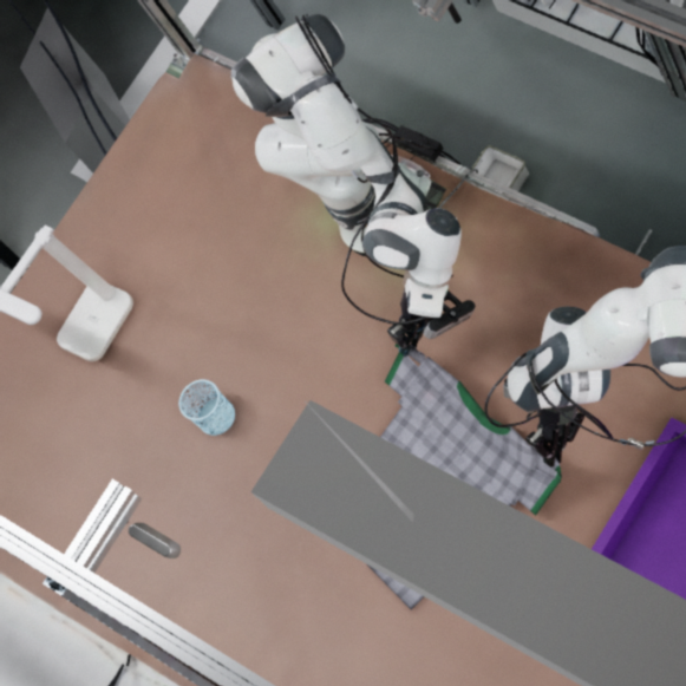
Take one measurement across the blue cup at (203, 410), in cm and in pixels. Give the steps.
Actual size: about 8.2 cm
Edges: (193, 422), (221, 393)
Size in pixels = sqrt((221 - 193)^2 + (422 - 393)^2) = 40 px
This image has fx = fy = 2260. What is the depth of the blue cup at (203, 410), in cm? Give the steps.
Distance from the camera = focal length * actual size / size in pixels = 2260 * 8.2 / 40 = 463.3 cm
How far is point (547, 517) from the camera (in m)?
4.371
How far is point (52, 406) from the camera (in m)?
4.840
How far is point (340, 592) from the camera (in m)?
4.451
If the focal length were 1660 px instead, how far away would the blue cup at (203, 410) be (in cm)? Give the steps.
Distance from the camera = focal length * actual size / size in pixels = 1660 * 8.2 / 40 = 340.3 cm
